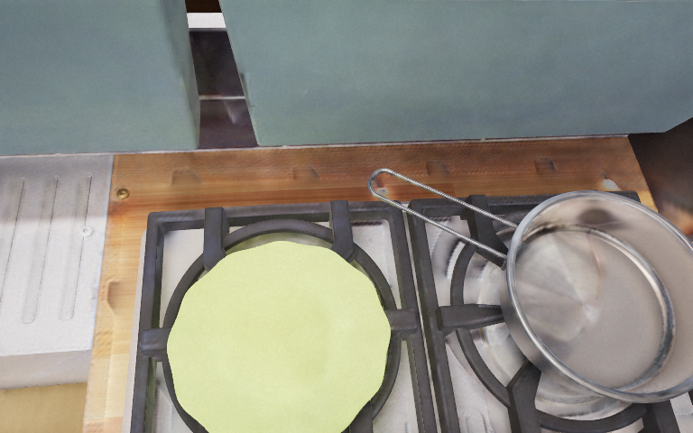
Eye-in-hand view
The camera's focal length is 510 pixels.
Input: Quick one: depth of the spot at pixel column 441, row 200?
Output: Estimated at 28.1 centimetres.
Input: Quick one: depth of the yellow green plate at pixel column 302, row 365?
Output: Estimated at 22.6 centimetres.
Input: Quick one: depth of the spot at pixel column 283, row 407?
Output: Estimated at 21.6 centimetres.
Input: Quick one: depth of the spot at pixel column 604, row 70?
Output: Estimated at 20.9 centimetres.
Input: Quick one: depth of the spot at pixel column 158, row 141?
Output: Estimated at 24.1 centimetres.
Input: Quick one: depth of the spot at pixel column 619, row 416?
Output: Estimated at 23.5 centimetres.
